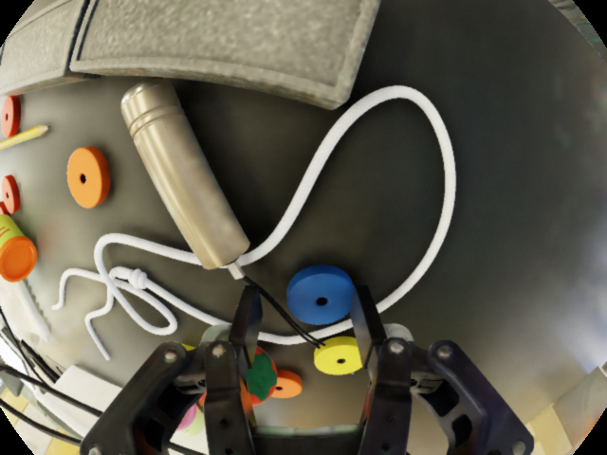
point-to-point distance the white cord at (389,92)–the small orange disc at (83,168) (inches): 6.3
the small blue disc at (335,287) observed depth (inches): 4.6
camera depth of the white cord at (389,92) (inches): 3.3
